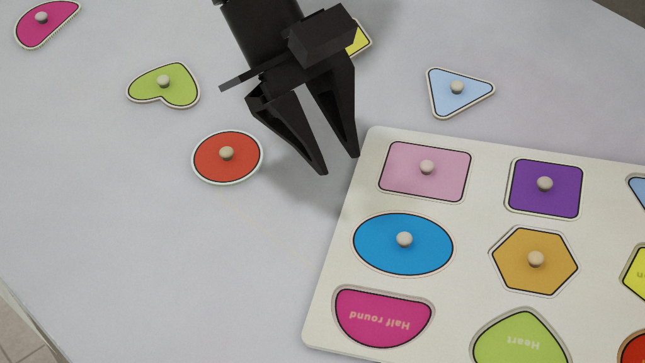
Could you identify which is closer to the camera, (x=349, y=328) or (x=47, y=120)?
(x=349, y=328)

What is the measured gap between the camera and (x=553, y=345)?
0.694 meters

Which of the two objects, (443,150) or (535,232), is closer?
(535,232)

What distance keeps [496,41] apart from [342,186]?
0.766 ft

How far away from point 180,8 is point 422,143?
1.058ft

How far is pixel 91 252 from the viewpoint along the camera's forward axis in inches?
30.88

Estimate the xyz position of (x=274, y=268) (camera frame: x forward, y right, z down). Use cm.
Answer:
(76.0, -4.0, 7.1)

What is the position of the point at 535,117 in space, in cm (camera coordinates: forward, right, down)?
(84.5, 19.5, -5.8)

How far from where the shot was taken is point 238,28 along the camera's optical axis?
28.02 inches

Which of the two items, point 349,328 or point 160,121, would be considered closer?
point 349,328

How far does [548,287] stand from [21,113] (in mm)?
522

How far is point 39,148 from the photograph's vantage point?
0.866 meters

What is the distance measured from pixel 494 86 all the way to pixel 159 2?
37.1cm

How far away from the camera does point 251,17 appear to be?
0.702 metres

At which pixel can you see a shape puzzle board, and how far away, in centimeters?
(586, 324), 70.0 centimeters

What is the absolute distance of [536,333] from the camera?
70.1cm

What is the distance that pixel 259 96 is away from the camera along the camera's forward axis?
730 mm

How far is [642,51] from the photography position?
0.889 meters
